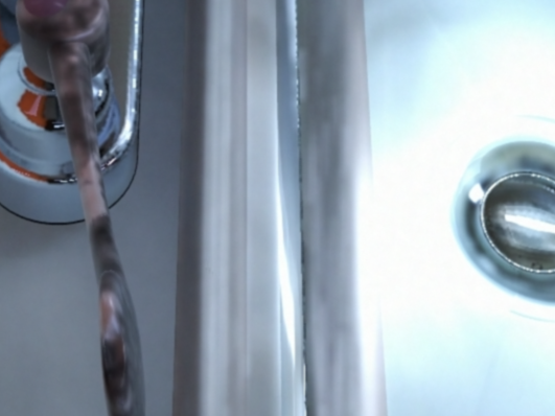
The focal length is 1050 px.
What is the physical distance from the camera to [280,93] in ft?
0.956

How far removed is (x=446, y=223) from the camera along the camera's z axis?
0.413 metres

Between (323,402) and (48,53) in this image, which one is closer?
(48,53)

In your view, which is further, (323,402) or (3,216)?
(323,402)

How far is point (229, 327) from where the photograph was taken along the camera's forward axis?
0.257 metres

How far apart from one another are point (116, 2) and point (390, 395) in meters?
0.177

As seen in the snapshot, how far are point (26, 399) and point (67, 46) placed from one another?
0.281 ft

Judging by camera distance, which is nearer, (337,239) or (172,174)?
(172,174)

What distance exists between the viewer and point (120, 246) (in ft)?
0.869

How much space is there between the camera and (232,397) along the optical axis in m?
0.249

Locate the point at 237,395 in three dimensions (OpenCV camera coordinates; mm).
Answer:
(-9, 45, 250)

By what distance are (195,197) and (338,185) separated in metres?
0.142

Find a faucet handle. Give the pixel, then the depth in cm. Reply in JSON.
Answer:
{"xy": [68, 35], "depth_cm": 21.2}

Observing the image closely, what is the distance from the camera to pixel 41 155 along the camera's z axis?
0.794 feet

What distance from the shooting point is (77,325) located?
0.832 feet

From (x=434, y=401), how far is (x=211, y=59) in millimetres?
157

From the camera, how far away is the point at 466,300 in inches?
15.66

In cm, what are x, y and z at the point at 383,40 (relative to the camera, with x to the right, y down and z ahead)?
(4.4, -7.0, 44.5)
